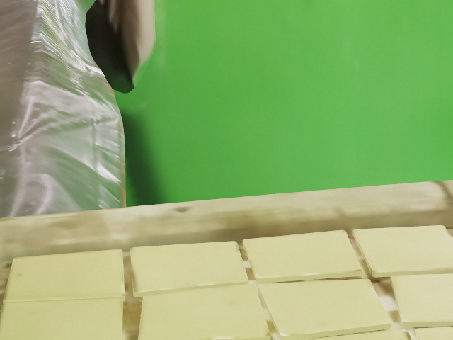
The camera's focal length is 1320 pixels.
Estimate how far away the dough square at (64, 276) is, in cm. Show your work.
True size: about 4.5 cm
Opposite edges: (8, 277), (123, 275)
Size in the image = sqrt((123 - 8)^2 + (277 - 275)^2) = 115 px
Distance = focal length * true size / size in the image = 1320 * 4.5 / 115 = 51.7 cm
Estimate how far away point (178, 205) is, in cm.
56.2
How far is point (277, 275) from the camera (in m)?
0.507
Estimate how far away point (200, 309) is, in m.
0.479
